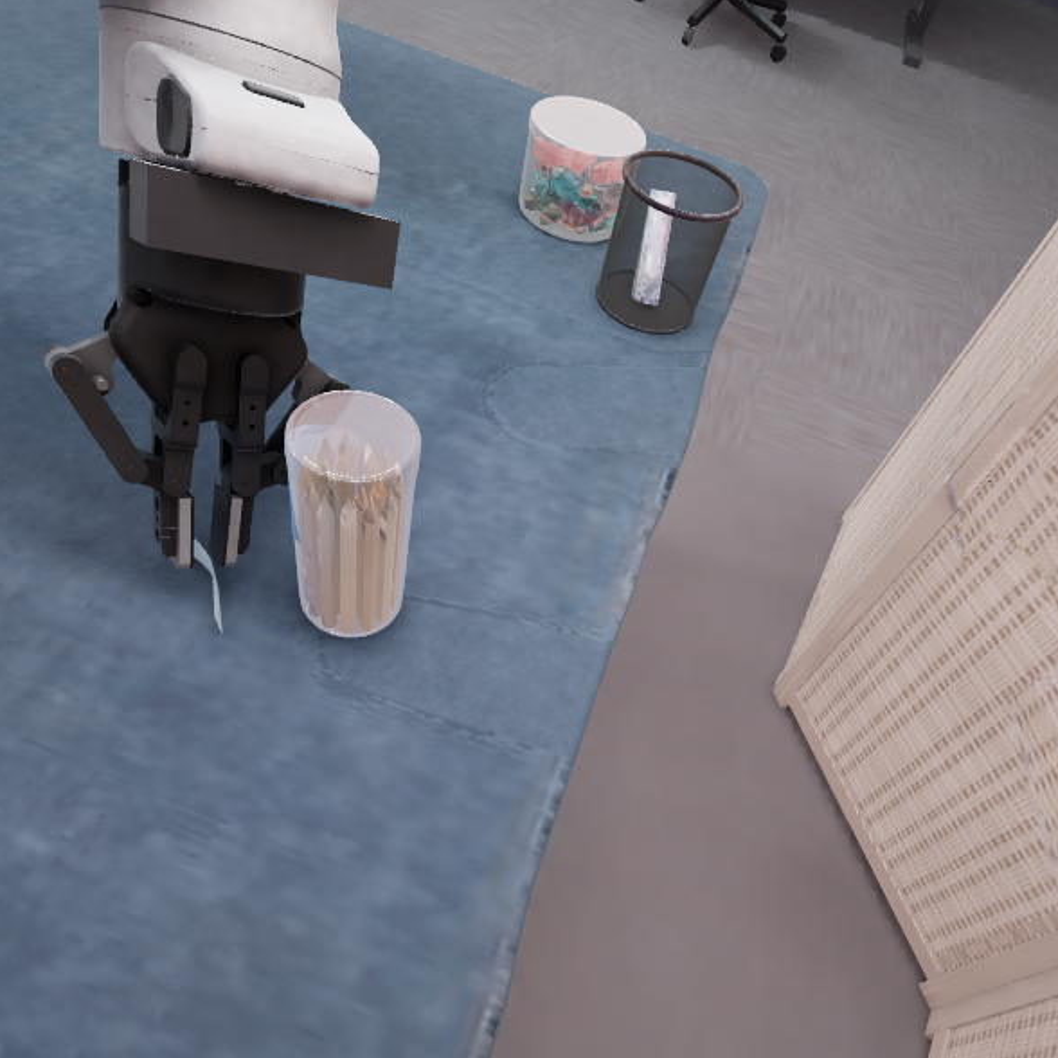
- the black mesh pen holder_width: 79 mm
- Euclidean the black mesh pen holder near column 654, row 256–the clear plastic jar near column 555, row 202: 132 mm
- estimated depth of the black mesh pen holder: 591 mm
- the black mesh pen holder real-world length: 129 mm
